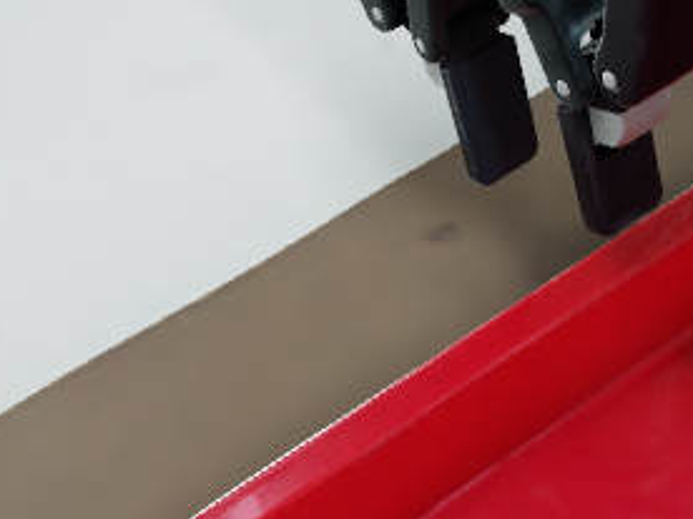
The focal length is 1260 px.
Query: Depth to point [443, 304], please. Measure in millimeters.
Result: 403 mm.
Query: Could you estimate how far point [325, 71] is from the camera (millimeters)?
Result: Depth: 495 mm.
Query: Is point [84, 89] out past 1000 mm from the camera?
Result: nope
